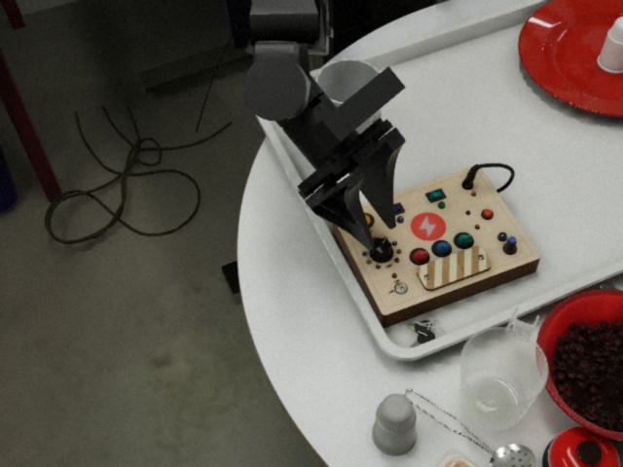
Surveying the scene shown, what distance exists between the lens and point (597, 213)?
94.4cm

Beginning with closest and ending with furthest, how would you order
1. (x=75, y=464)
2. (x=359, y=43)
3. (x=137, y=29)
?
(x=359, y=43) < (x=75, y=464) < (x=137, y=29)

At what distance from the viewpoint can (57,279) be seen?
1828 mm

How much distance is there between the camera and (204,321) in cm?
174.1

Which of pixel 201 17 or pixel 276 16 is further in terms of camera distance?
pixel 201 17

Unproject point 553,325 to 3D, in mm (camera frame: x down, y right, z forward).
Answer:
(94, 248, 809)

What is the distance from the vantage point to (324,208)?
32.76 inches

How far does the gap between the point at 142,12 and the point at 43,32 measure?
30.0 cm

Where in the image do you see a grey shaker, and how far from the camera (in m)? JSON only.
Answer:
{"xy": [399, 428], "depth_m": 0.746}

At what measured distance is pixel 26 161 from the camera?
6.731ft

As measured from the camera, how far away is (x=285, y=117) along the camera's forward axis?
70.6 centimetres

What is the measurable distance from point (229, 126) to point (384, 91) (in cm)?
140.7

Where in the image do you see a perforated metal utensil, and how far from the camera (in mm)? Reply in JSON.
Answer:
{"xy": [514, 447], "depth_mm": 781}

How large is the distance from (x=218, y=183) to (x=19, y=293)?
536 millimetres

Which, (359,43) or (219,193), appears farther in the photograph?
(219,193)

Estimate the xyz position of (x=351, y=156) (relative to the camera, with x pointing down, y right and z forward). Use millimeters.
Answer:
(-74, 39, 753)

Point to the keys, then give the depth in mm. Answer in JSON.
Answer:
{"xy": [421, 325], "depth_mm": 858}

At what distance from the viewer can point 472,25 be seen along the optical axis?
1.125 metres

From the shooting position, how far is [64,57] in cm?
228.6

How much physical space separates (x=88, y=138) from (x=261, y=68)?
149.7 cm

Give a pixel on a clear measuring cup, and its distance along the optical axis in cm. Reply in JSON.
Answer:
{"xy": [503, 356], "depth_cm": 80.5}
